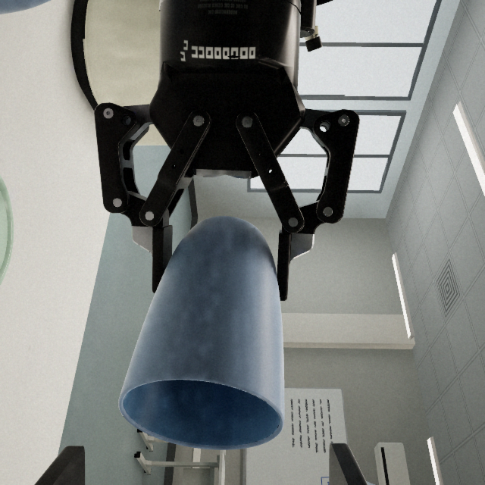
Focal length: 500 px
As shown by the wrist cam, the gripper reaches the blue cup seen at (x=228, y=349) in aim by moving up.
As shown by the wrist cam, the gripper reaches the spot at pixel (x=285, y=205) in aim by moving up.
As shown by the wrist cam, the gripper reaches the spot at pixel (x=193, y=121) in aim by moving up.
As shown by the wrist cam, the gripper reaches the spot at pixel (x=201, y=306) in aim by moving up.
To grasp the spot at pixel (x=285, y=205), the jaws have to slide right.
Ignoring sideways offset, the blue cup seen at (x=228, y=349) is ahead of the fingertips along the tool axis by 28 millimeters.
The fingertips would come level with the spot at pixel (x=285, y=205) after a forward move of 81 millimeters.
